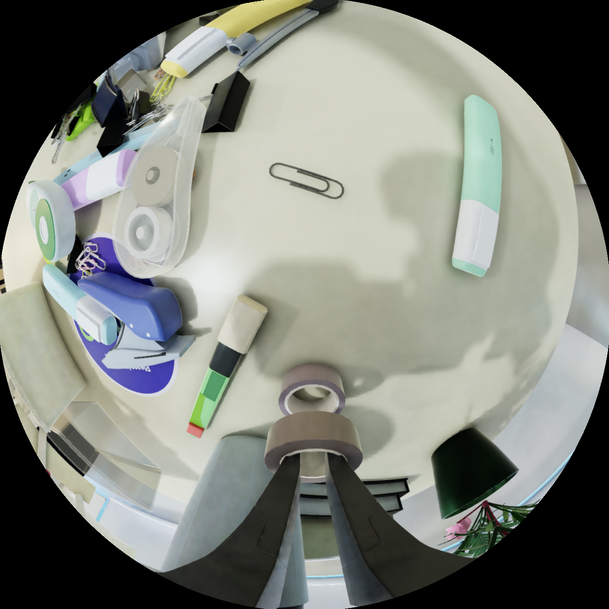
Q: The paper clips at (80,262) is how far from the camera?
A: 9 centimetres.
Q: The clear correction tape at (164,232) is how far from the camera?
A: 7 centimetres.
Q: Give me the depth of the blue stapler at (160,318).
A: 8 centimetres.
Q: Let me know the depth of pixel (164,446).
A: 16 centimetres.
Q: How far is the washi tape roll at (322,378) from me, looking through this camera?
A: 10 centimetres.
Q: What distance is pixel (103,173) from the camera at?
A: 6 centimetres.
